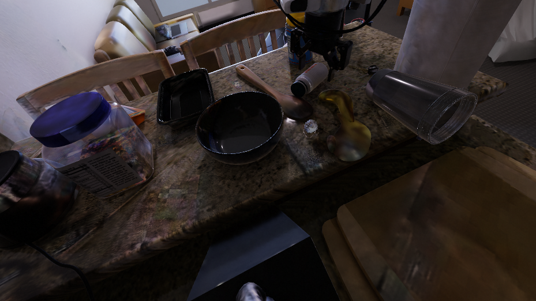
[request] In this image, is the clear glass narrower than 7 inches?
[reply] Yes.
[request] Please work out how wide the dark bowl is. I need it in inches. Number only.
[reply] 7.1
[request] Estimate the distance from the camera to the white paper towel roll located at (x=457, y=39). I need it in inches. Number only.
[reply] 15.0
